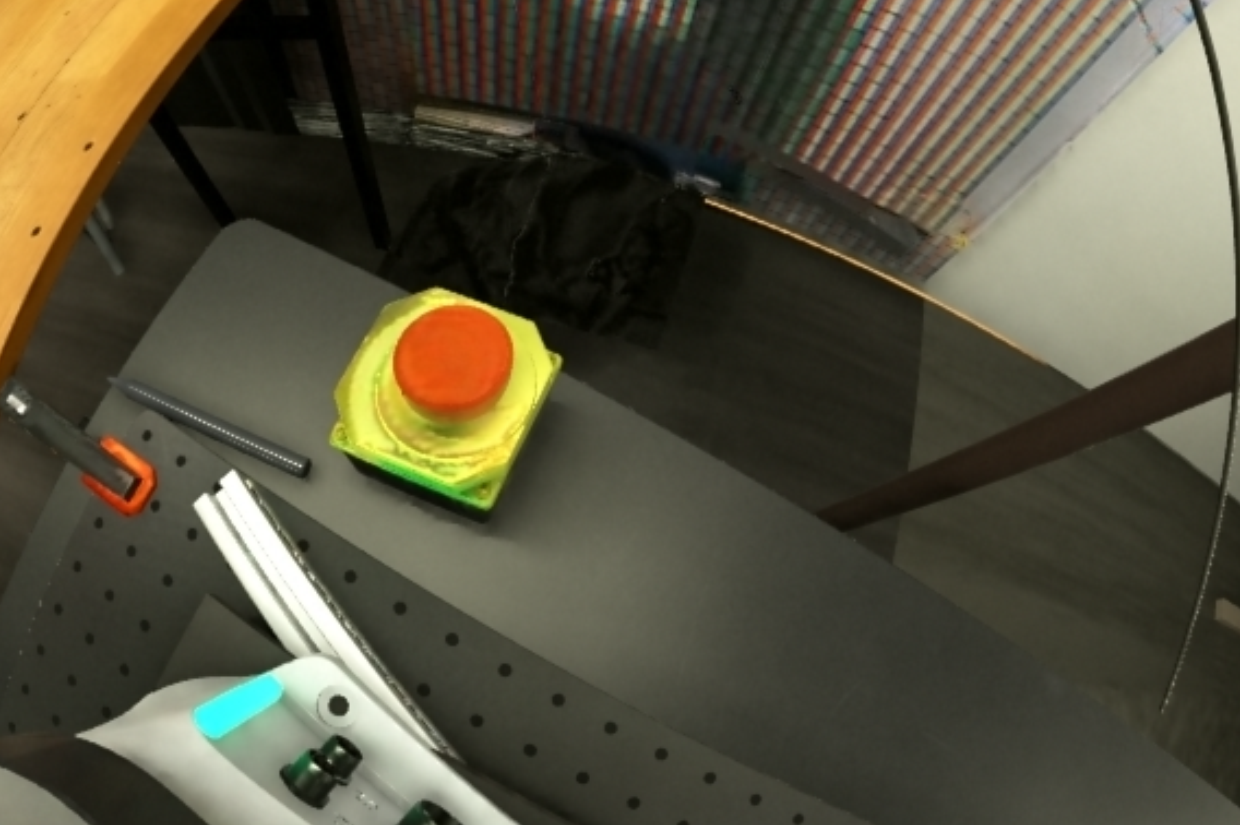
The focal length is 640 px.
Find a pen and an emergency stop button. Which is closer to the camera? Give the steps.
Pen: at (273, 450), depth: about 28.1 cm
Emergency stop button: at (433, 359), depth: about 20.3 cm
Depths: 20.3 < 28.1
Closer: emergency stop button
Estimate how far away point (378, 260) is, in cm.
129.5
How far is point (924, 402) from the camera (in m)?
1.343
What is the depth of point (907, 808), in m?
0.287
